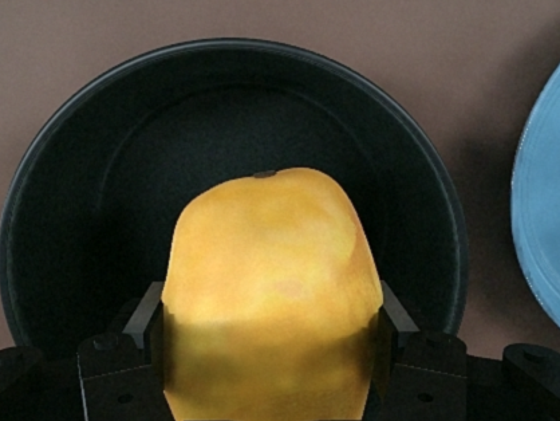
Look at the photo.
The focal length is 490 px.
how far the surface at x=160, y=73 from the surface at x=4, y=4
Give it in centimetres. Close to 11.1 centimetres.
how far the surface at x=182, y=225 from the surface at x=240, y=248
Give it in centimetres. Close to 2.0 centimetres.
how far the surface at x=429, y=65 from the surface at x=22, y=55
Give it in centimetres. Close to 20.4 centimetres.
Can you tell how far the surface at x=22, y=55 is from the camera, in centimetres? It's roughly 23.9 centimetres from the lens.
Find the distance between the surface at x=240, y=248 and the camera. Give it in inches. It's 4.6 inches away.
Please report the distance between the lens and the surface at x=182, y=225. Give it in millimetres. I'd estimate 128 millimetres.
